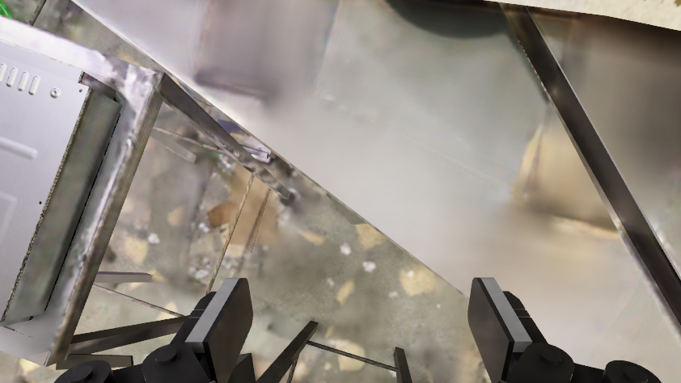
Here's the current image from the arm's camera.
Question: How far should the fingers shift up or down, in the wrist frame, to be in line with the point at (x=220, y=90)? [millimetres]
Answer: Up: 67 mm.

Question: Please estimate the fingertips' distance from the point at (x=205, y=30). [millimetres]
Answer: Approximately 199 mm.

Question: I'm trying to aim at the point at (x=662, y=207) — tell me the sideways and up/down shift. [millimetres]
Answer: Right: 179 mm, up: 4 mm.

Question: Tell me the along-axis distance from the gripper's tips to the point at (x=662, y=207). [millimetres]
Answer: Approximately 80 mm.

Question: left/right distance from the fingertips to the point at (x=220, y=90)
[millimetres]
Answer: Left: 89 mm.

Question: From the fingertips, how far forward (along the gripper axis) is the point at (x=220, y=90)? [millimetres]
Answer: Approximately 122 mm.

